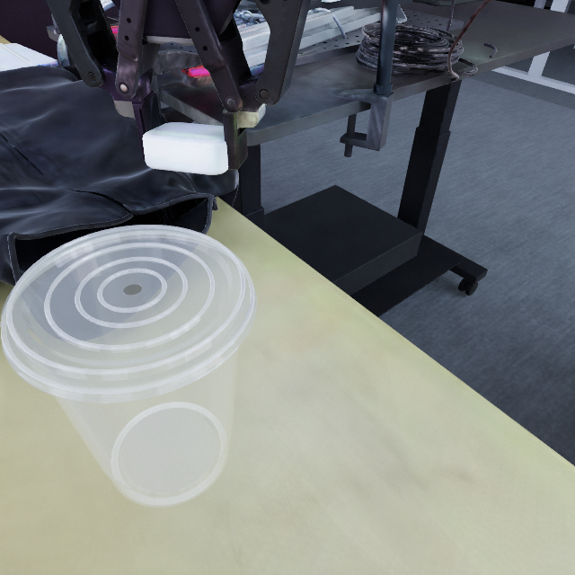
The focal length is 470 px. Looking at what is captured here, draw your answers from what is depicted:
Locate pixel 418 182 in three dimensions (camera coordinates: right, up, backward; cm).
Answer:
(38.7, 31.0, -137.7)

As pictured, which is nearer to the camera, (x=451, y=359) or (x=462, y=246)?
(x=451, y=359)

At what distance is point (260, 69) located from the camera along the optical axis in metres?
0.647

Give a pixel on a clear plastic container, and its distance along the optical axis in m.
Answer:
(172, 331), 0.163 m

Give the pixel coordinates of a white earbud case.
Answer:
(196,142)

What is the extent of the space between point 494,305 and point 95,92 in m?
1.246

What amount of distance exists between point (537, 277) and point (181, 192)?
148.0 cm

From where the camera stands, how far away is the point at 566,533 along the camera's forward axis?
9.05 inches

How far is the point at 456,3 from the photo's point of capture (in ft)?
3.252

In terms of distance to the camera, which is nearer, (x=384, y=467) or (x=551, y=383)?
(x=384, y=467)

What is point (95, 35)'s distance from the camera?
0.887ft

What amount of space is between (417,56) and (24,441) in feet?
2.106

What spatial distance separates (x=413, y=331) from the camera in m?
1.322

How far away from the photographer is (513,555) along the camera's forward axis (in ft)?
0.725

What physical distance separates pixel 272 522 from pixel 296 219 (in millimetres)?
1200

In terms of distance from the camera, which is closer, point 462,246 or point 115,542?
point 115,542

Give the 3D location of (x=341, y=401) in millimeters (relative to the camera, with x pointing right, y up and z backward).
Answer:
(33, -70, -286)

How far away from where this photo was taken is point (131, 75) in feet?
0.848

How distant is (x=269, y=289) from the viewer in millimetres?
364
